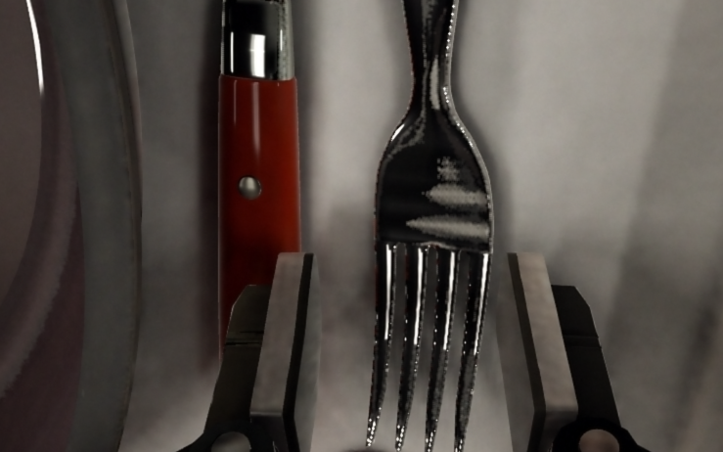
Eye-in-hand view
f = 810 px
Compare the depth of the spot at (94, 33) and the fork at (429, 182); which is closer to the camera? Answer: It's the spot at (94, 33).
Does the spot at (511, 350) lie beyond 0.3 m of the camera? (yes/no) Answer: no
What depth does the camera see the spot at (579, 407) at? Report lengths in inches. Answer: It's about 4.7 in away.
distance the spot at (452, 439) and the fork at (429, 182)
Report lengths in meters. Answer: 0.064 m or so.
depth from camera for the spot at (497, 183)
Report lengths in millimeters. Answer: I'd estimate 154 mm.
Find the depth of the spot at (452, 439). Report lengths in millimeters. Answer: I'd estimate 181 mm.
